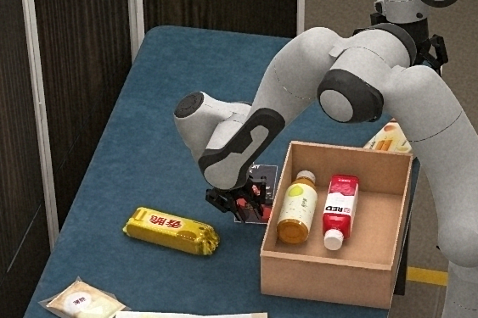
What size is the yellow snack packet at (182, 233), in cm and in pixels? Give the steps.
Real size ≈ 19.2 cm
Endpoints: (129, 219), (218, 244)
Apparent size = sqrt((218 - 129)^2 + (244 - 219)^2) = 92 px
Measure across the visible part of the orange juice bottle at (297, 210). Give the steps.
Real size ≈ 6.7 cm
Endpoints: (281, 206), (313, 214)
Apparent size = sqrt((313 - 281)^2 + (214 - 206)^2) = 33 px
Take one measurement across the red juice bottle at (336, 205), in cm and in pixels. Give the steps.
Real size ≈ 6.3 cm
Endpoints: (326, 203), (355, 209)
Apparent size = sqrt((355 - 326)^2 + (209 - 203)^2) = 30 px
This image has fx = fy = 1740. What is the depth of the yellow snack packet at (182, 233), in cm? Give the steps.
Depth = focal length * real size / apparent size = 1740 * 19.2 / 92 = 363.1 cm
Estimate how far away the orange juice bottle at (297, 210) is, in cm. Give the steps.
Depth = focal length * real size / apparent size = 1740 * 6.7 / 33 = 353.3 cm
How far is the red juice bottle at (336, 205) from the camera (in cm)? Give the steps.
Depth = focal length * real size / apparent size = 1740 * 6.3 / 30 = 365.4 cm
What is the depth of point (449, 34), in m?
5.399
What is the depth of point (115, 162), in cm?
380.8
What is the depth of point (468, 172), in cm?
302.2
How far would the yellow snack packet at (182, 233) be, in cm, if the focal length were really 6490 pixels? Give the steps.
Depth = focal length * real size / apparent size = 6490 * 19.2 / 92 = 1354.4 cm
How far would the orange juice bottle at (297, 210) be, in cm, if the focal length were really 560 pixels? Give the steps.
Depth = focal length * real size / apparent size = 560 * 6.7 / 33 = 113.7 cm
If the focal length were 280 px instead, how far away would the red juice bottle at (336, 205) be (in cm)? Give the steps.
Depth = focal length * real size / apparent size = 280 * 6.3 / 30 = 58.8 cm
